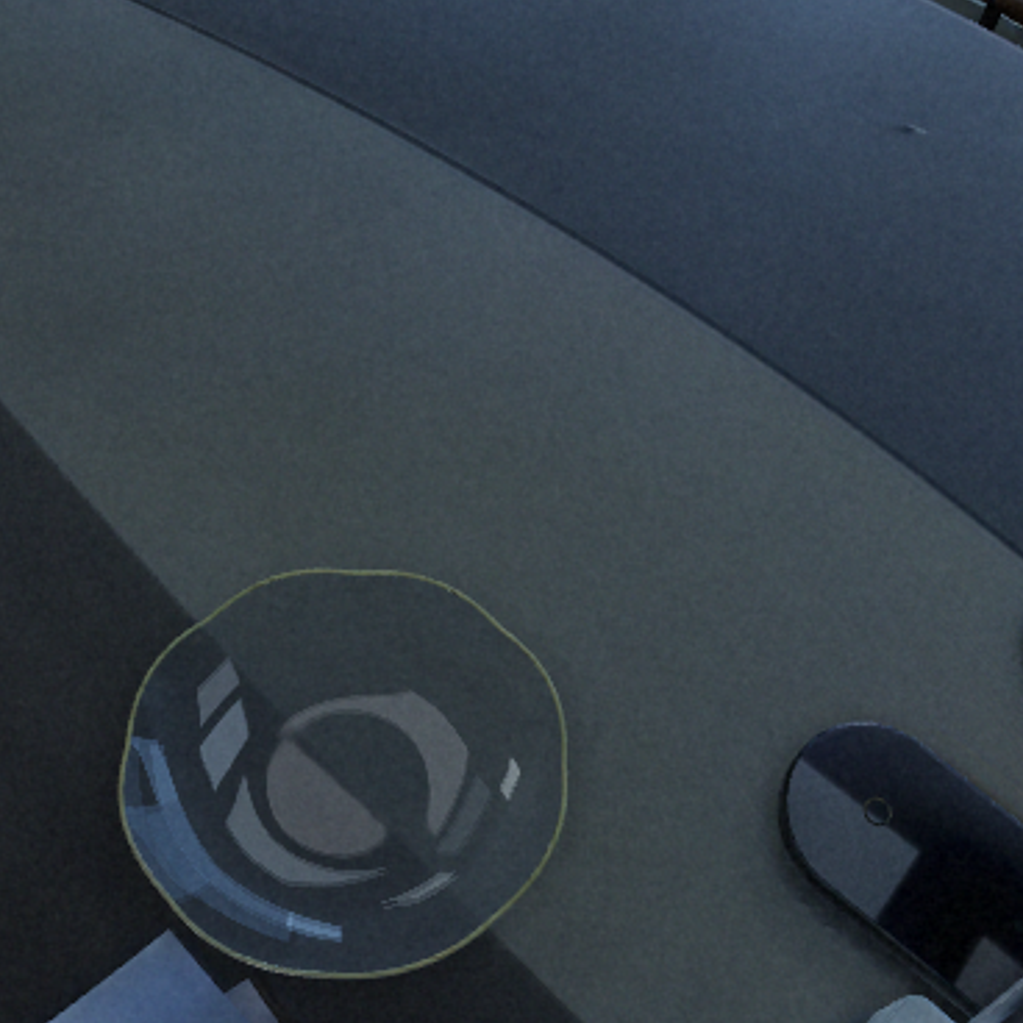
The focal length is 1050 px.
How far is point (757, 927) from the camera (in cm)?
34.1
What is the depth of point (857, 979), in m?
0.328
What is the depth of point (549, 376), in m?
0.482
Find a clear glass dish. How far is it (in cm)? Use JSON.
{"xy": [393, 782], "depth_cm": 37.0}
